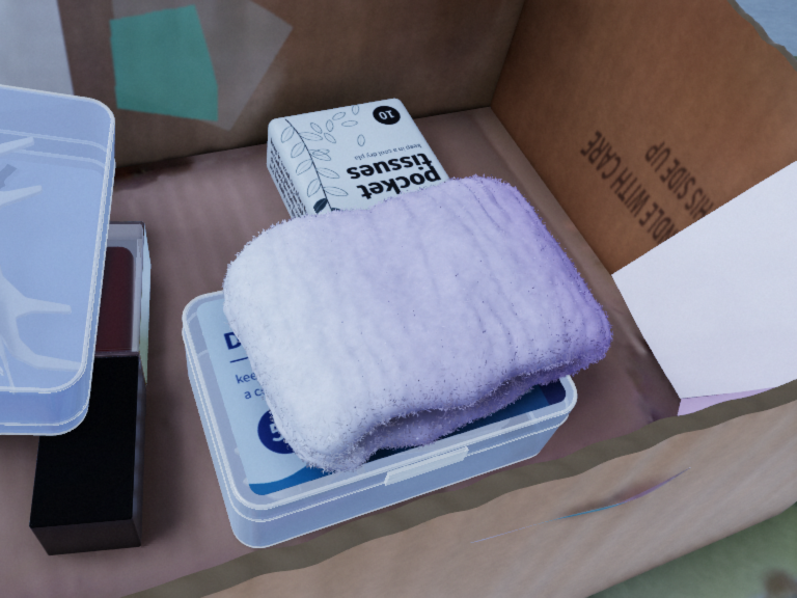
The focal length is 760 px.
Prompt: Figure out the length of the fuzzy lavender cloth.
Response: 7.6cm.

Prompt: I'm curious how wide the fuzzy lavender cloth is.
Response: 5.4cm.

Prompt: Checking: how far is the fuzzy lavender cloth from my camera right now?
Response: 15.1cm.

